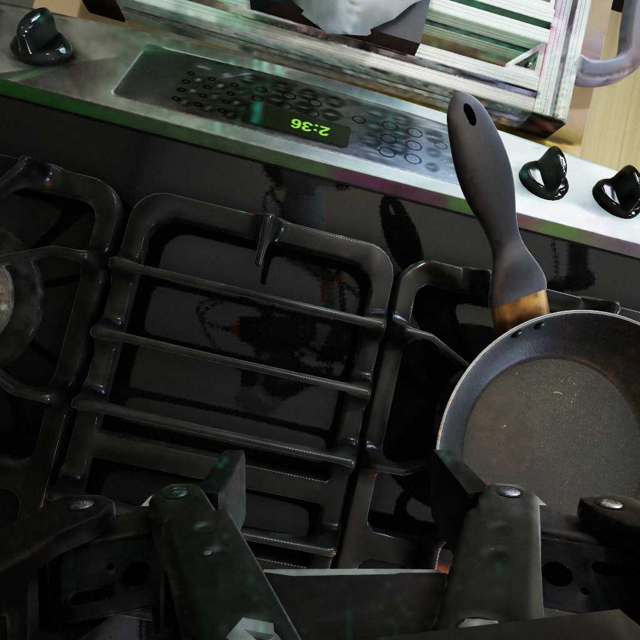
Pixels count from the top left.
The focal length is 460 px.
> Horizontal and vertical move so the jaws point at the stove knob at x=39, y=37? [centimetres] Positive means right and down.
[-23.7, -28.2]
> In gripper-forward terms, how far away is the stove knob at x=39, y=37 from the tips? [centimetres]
23.2
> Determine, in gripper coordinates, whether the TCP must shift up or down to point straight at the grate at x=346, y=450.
down
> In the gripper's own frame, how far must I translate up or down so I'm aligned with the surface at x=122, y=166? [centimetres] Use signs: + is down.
-17.5
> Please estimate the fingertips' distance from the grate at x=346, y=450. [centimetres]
19.8
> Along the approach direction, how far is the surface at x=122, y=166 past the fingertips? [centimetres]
22.9
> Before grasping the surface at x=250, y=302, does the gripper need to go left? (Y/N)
Y
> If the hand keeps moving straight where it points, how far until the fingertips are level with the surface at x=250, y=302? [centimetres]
23.2
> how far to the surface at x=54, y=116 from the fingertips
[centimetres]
38.3
